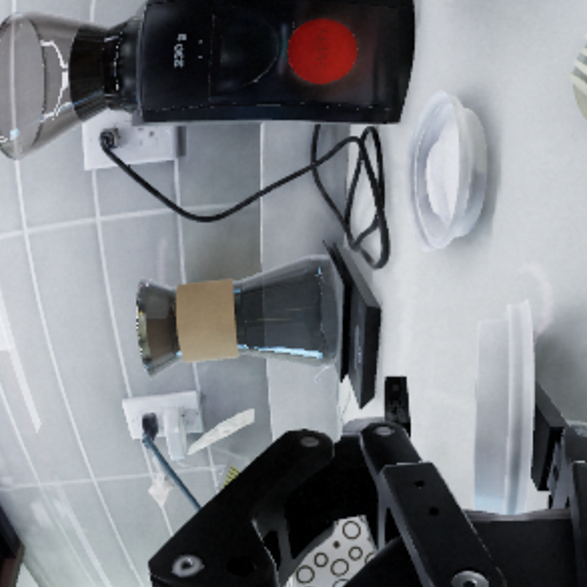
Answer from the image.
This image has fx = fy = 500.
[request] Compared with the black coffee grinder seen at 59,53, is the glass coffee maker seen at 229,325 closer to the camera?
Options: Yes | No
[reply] No
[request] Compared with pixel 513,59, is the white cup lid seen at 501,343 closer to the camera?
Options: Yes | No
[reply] Yes
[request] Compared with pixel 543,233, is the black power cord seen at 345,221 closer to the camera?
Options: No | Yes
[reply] No
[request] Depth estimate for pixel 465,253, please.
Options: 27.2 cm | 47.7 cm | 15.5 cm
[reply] 27.2 cm
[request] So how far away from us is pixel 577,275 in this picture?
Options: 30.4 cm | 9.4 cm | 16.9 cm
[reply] 16.9 cm
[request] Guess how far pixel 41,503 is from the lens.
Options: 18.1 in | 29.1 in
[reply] 29.1 in
